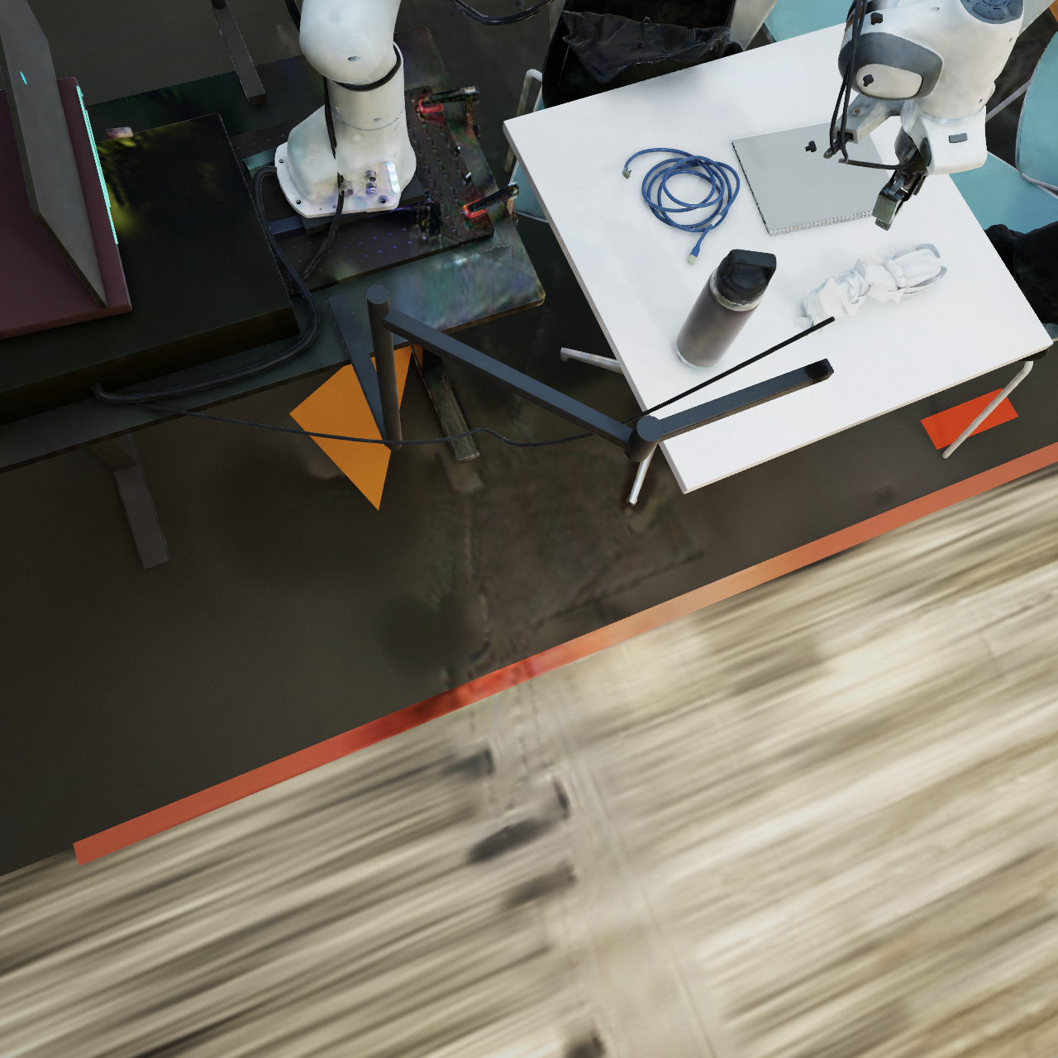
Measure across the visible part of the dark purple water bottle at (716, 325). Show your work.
Physical span: about 8.4 cm
Edges: (691, 310), (736, 337)
Span in pixels = sqrt((736 - 691)^2 + (337 - 310)^2) = 52 px
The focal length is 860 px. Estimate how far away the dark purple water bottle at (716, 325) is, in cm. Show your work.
Distance from the camera = focal length * physical span / span in pixels = 860 * 8.4 / 52 = 138.9 cm
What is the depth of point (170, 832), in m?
1.833
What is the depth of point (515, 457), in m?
2.151
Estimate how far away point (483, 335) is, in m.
2.234
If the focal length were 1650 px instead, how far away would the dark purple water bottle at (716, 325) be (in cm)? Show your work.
Distance from the camera = focal length * physical span / span in pixels = 1650 * 8.4 / 52 = 266.5 cm
